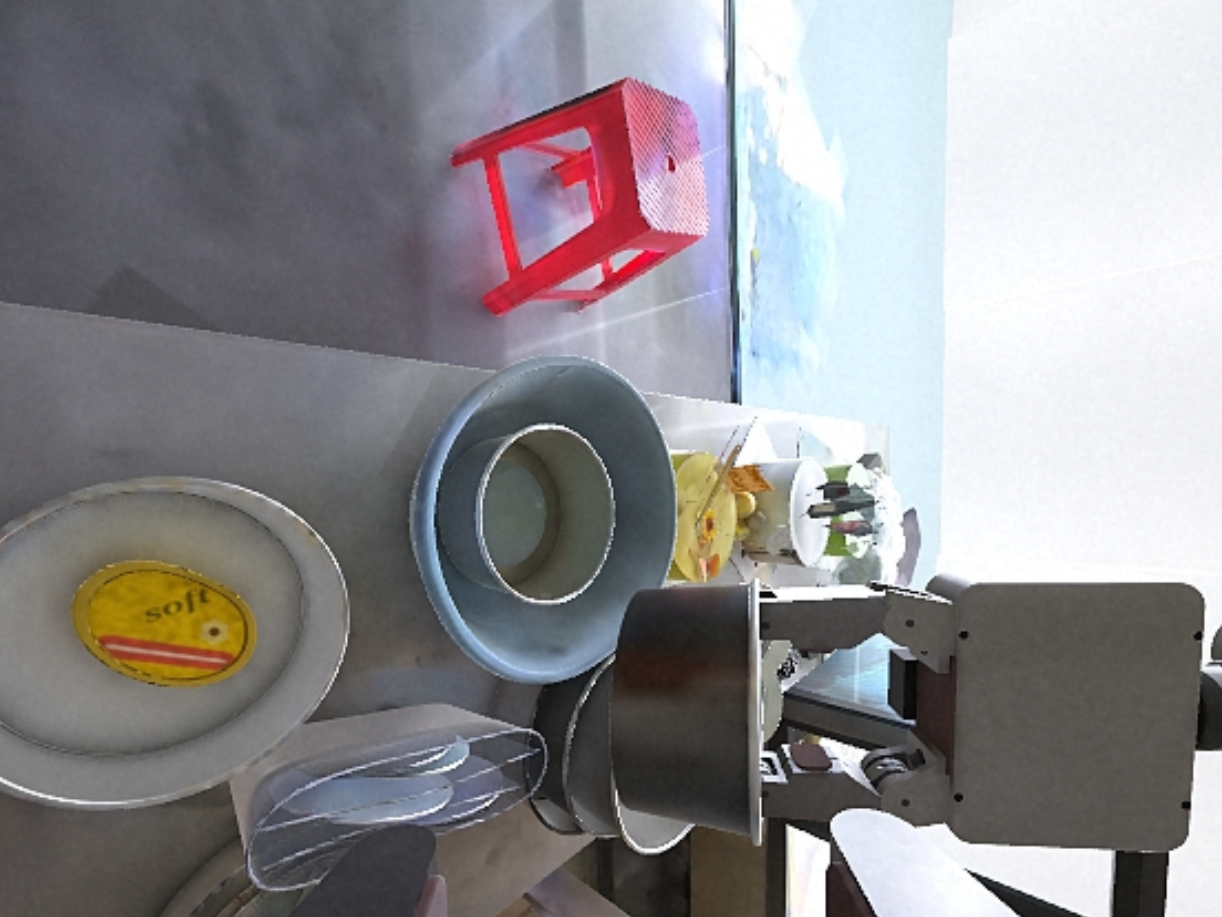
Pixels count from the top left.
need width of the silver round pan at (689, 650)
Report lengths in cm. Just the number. 7.9
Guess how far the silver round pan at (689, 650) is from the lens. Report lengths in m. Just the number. 0.282
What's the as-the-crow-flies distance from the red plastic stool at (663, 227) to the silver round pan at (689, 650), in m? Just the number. 1.058
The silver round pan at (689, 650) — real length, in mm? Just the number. 128
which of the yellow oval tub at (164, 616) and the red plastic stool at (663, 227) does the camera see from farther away red plastic stool
